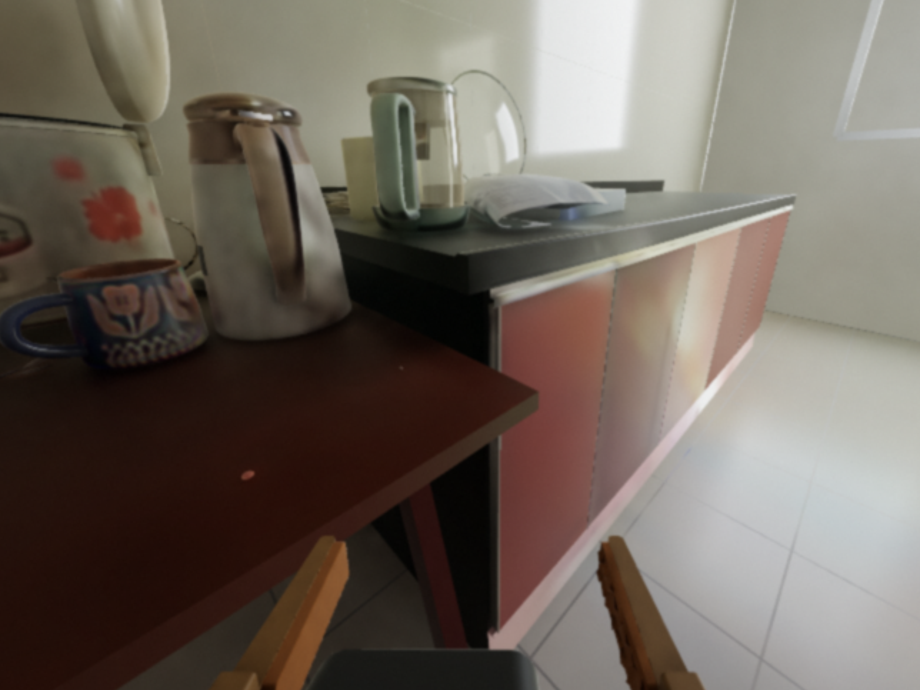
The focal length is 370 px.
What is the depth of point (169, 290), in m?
0.36
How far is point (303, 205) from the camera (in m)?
0.40
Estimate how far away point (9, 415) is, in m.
0.28
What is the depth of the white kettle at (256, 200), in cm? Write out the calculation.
Real size ≈ 24.3 cm
Endpoints: (232, 91), (287, 337)
Apparent size = √((287 − 232)² + (337 − 91)²) = 252 px
Distance = focal length × real size ÷ apparent size = 370 × 24.3 ÷ 252 = 35.7 cm
